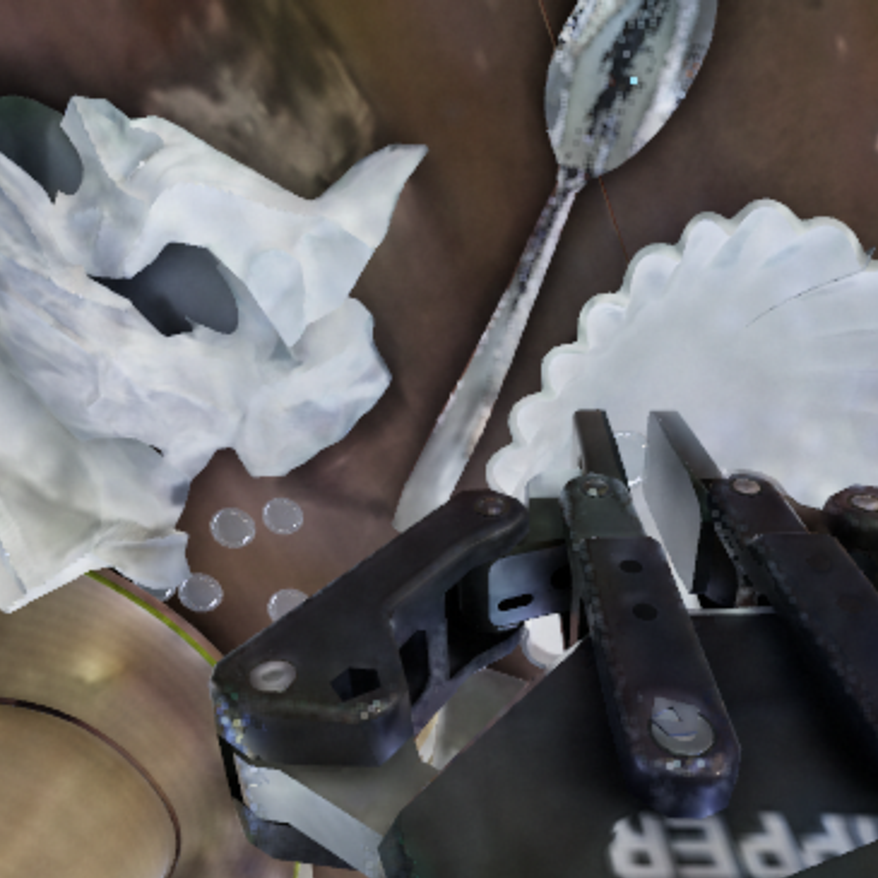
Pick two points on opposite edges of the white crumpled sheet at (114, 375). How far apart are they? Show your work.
Real size ≈ 14.8 cm
Opposite edges: (86, 572), (153, 115)
Size in pixels = √((153 - 86)² + (572 - 115)²) = 462 px
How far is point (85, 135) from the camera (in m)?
0.217
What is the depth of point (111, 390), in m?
0.230
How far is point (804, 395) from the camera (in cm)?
25.7
